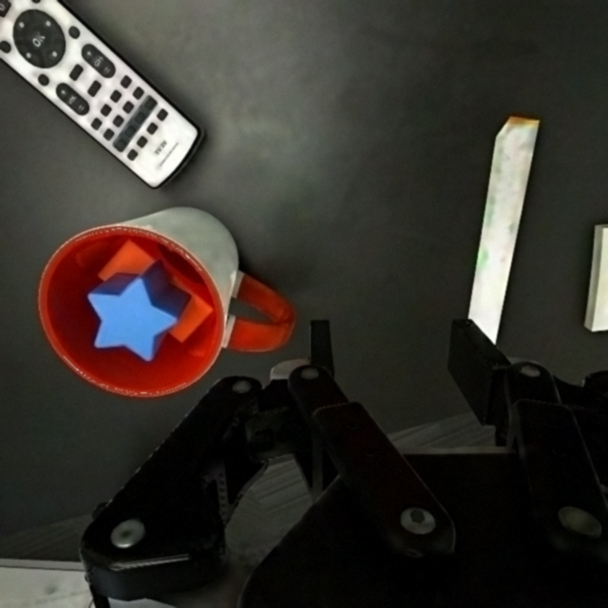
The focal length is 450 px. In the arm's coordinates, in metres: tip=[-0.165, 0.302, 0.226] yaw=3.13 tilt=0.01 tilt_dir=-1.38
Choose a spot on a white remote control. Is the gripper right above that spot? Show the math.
White remote control: at (103, 88)
Going straight down, the gripper lands at: (351, 242)
Gap right in the image ≈ -0.150 m
Gap up in the image ≈ 0.100 m
Image right, in the arm's axes = (cos(yaw), sin(yaw)) = (cos(3.13), sin(3.13)) = (-1.000, 0.012)
Image up, in the arm's axes = (-sin(yaw), cos(yaw)) = (-0.012, -1.000)
Move = gap right × image right + gap up × image up = -0.150 × (-1.000, 0.012) + 0.100 × (-0.012, -1.000) = (0.149, -0.102) m
Target = tip + move = (-0.165, 0.302) + (0.149, -0.102) = (-0.016, 0.200) m
Length of the move = √(0.149² + (-0.102)²) = 0.181 m
Lined up (within 0.02 m)? 0.181 ≥ 0.02, so no
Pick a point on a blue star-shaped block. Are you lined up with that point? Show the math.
Blue star-shaped block: at (134, 304)
Going straight down, the gripper lands at: (351, 242)
Gap right in the image ≈ -0.114 m
Gap up in the image ≈ -0.001 m
Image right, in the arm's axes = (cos(yaw), sin(yaw)) = (cos(3.13), sin(3.13)) = (-1.000, 0.012)
Image up, in the arm's axes = (-sin(yaw), cos(yaw)) = (-0.012, -1.000)
Move = gap right × image right + gap up × image up = -0.114 × (-1.000, 0.012) + (-0.001) × (-0.012, -1.000) = (0.114, 0.000) m
Target = tip + move = (-0.165, 0.302) + (0.114, 0.000) = (-0.051, 0.302) m
Length of the move = √(0.114² + 0.000²) = 0.114 m
Lined up (within 0.02 m)? 0.114 ≥ 0.02, so no
